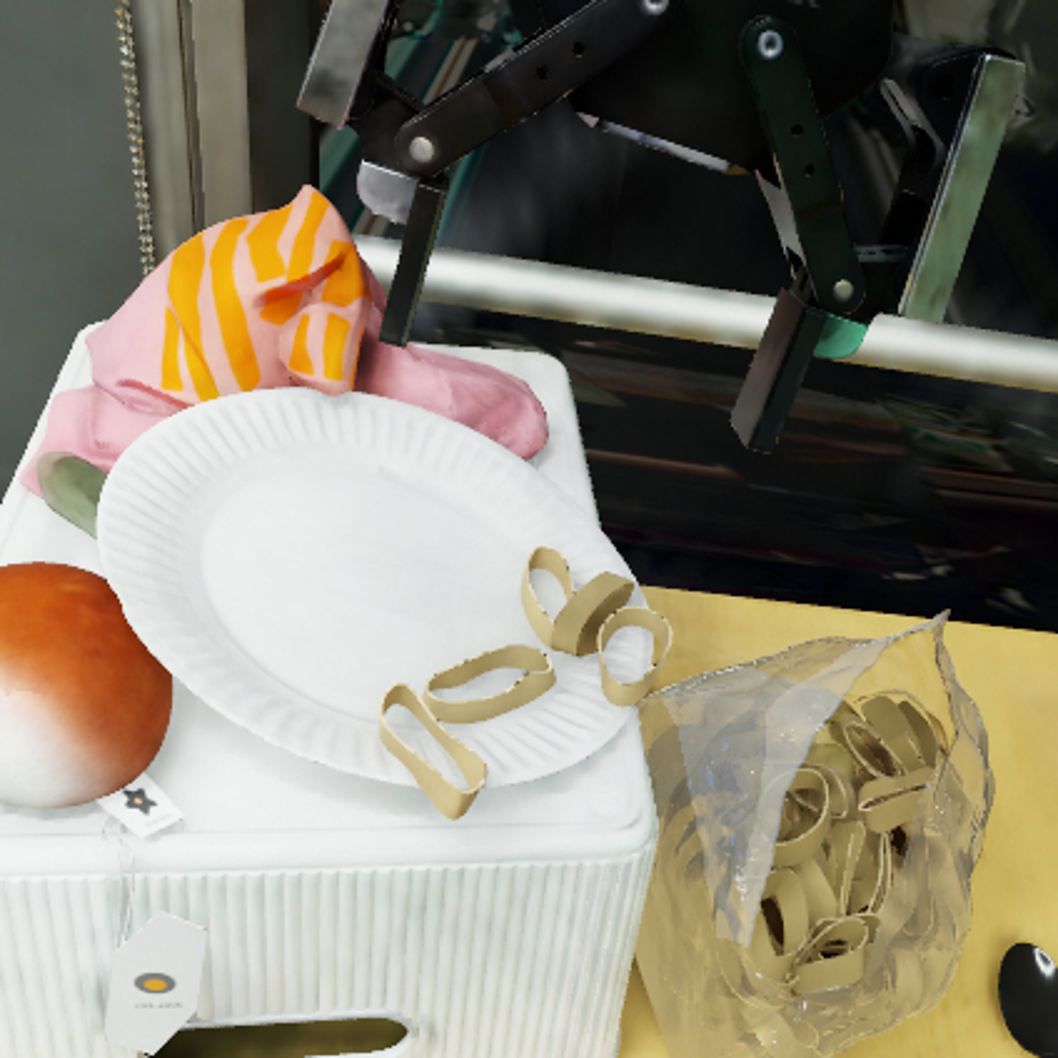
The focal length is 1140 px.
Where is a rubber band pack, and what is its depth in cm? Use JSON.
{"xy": [754, 867], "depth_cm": 42.1}
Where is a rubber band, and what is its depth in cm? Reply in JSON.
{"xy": [425, 777], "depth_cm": 37.7}
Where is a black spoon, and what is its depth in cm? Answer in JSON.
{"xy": [1029, 1004], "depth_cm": 57.6}
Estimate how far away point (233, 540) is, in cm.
45.2
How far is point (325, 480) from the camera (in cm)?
50.3
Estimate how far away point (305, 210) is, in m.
0.53
